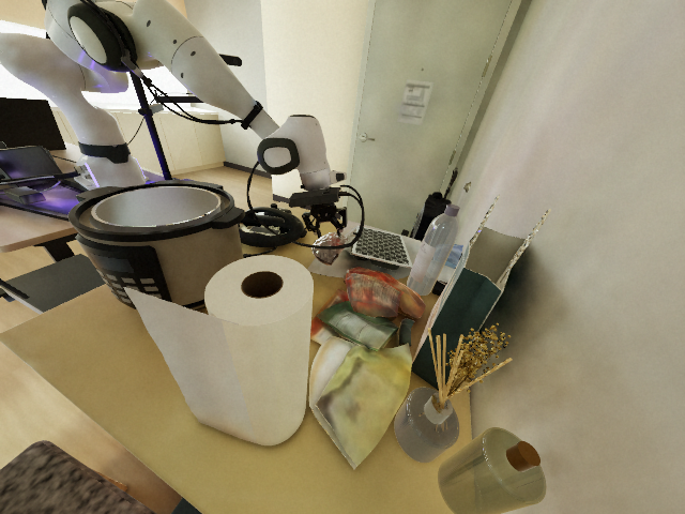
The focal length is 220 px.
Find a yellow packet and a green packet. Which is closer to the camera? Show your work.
Yellow packet: at (366, 383), depth ≈ 37.7 cm
Green packet: at (361, 330), depth ≈ 47.6 cm
Compare the depths: 37.7 < 47.6
Closer to the camera: yellow packet
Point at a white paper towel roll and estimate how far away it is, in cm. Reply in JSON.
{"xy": [243, 366], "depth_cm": 21.8}
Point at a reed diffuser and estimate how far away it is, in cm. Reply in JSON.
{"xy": [414, 432], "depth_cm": 31.3}
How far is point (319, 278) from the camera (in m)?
0.671
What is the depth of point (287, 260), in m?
0.262
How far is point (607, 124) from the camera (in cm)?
32.9
